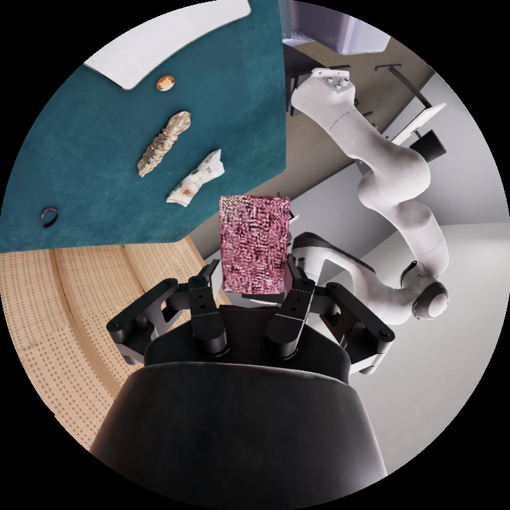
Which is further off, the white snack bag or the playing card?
The white snack bag
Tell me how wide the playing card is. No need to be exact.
6 centimetres
